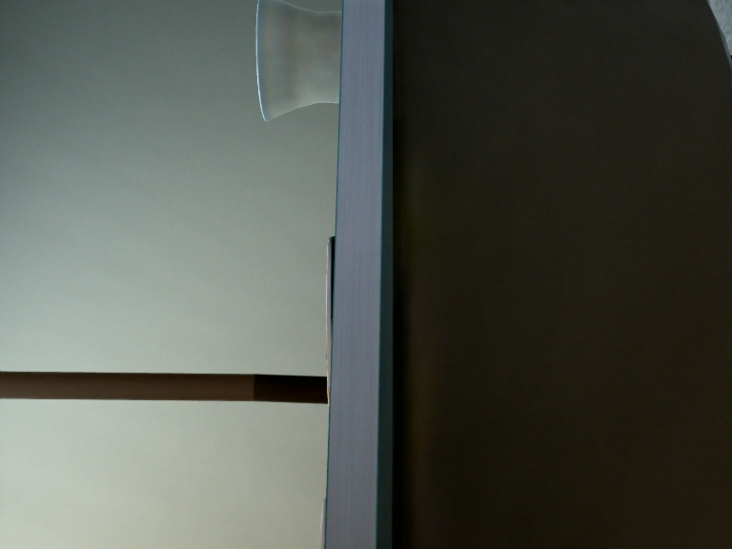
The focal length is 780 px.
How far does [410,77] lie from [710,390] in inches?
4.16

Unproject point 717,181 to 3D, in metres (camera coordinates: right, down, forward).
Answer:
(0.088, -0.023, 0.194)

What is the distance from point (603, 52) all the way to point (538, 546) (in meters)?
0.122

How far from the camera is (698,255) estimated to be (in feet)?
0.626

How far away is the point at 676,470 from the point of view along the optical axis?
0.598ft

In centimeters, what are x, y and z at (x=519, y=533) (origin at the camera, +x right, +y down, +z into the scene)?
(3.4, 5.6, 16.9)

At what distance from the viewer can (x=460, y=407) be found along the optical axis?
173mm

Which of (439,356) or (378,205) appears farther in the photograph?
(439,356)

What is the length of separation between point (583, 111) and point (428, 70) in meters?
0.040

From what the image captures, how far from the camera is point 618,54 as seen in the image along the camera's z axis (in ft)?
0.650

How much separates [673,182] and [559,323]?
4.7 centimetres

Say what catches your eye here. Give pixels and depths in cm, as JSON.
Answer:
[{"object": "teal booklet", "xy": [362, 179], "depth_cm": 8.5}]

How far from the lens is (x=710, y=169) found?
0.194 m

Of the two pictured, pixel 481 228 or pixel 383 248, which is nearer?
pixel 383 248

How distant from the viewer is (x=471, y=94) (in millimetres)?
193

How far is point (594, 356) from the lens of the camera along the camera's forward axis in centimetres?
18.2

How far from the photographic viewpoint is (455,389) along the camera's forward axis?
6.84 inches
